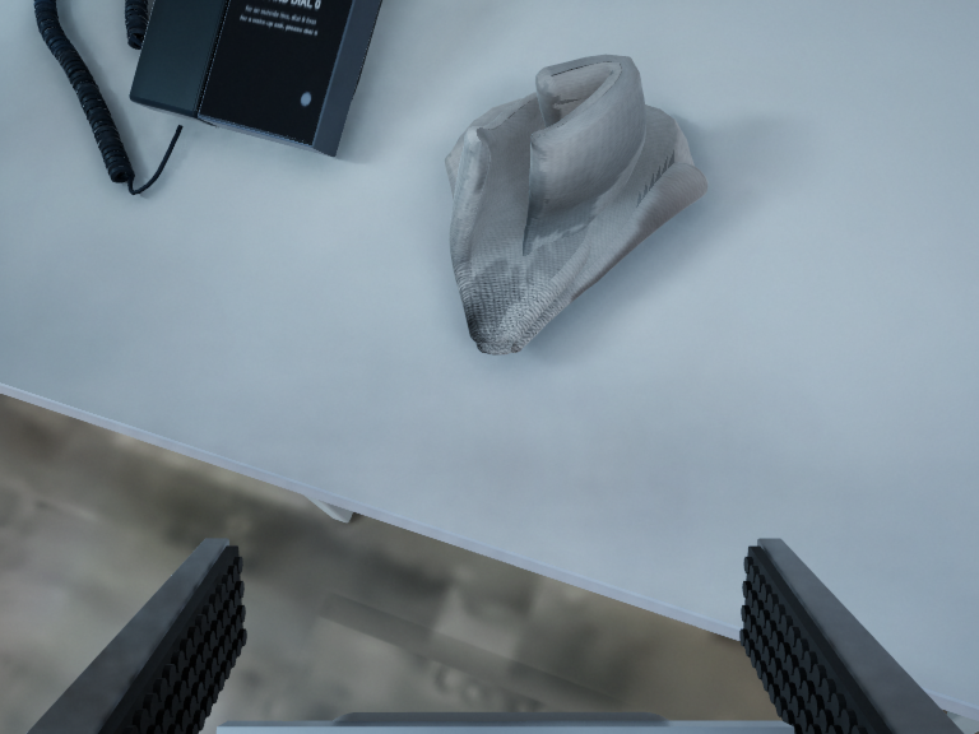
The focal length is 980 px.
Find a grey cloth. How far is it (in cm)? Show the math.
Position in the image: (539, 172)
Edge pixels: (453, 272), (650, 105)
Size in the image = sqrt((650 - 453)**2 + (272 - 105)**2) = 258 px
Physical size ~ 10.2 cm
Depth = focal length * physical size / size in the image = 980 * 10.2 / 258 = 38.7 cm
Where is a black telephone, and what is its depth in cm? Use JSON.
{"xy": [180, 33], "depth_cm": 48.6}
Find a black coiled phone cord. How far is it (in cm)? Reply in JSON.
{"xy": [74, 69], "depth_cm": 54.0}
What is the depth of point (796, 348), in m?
0.378
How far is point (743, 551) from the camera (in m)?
0.350
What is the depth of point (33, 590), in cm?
129.5
